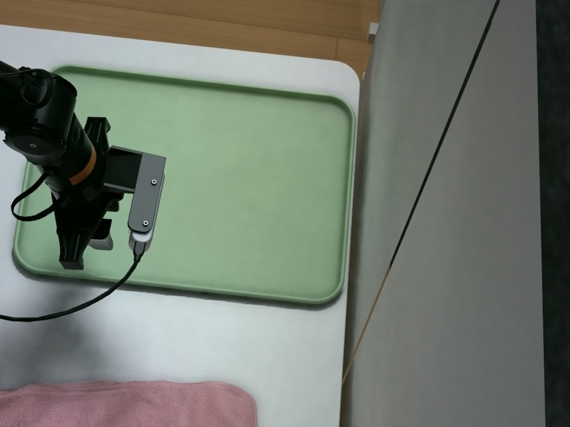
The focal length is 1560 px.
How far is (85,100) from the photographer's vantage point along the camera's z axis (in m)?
1.83

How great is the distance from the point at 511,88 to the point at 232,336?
31.58 inches

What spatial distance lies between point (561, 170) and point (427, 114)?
4.590 feet

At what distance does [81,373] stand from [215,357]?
14.7 cm

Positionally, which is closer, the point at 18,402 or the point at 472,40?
the point at 472,40

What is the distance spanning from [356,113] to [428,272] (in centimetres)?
62.3

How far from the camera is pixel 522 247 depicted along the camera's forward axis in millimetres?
914

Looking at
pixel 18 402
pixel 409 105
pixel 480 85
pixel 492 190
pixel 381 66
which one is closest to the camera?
pixel 492 190

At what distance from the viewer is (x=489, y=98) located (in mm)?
1056

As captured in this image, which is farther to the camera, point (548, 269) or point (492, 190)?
point (548, 269)

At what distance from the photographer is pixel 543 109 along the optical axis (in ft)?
8.97

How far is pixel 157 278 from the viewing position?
174.5 cm

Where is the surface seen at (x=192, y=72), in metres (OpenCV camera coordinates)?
(-0.110, -0.168, 1.856)

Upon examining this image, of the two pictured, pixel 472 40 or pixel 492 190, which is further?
pixel 472 40

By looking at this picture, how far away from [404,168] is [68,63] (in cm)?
55.4

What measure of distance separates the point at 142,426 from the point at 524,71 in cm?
83.8

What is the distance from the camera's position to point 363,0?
9.177 ft

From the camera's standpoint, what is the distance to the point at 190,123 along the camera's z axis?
1826 mm

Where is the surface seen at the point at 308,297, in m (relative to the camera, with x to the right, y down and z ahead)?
(0.027, 0.094, 1.752)

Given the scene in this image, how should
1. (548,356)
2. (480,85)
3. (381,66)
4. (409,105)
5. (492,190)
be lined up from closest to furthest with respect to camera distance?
(492,190), (480,85), (409,105), (381,66), (548,356)

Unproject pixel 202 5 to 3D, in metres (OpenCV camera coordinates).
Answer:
(-0.146, -0.368, 2.763)

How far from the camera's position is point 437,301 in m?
1.20

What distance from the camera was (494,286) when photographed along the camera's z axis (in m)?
0.99
